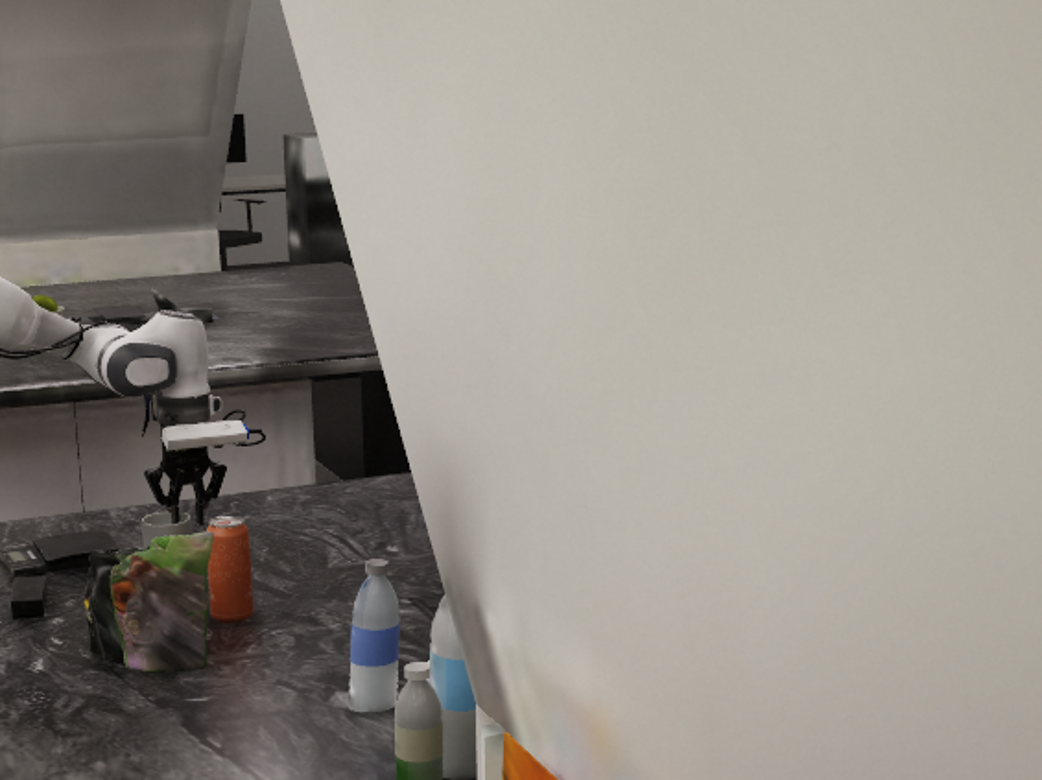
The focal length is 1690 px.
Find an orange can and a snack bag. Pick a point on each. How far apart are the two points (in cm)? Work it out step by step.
Orange can: at (225, 544), depth ≈ 256.8 cm
Snack bag: at (153, 607), depth ≈ 239.5 cm
Offset across the image ≈ 11.9 cm
Depth offset = 256.8 - 239.5 = 17.3 cm
Distance = √(offset across the image² + depth offset²) = √(11.9² + 17.3²) = 21.0 cm
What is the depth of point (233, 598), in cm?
259.5
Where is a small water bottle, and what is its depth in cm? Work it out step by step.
Pixel: (373, 657)
Edges: (372, 713), (377, 559)
Size in pixels = √((377 - 372)² + (713 - 559)²) = 154 px
Actual size ≈ 21.3 cm
Distance = focal length × actual size / size in pixels = 1690 × 21.3 / 154 = 233.7 cm
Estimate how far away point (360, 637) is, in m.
2.23
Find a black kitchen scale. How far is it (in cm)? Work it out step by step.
Pixel: (59, 557)
Edges: (3, 562), (115, 543)
Size in pixels = √((115 - 3)² + (562 - 543)²) = 114 px
Actual size ≈ 19.0 cm
Distance = focal length × actual size / size in pixels = 1690 × 19.0 / 114 = 281.7 cm
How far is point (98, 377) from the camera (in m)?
2.73
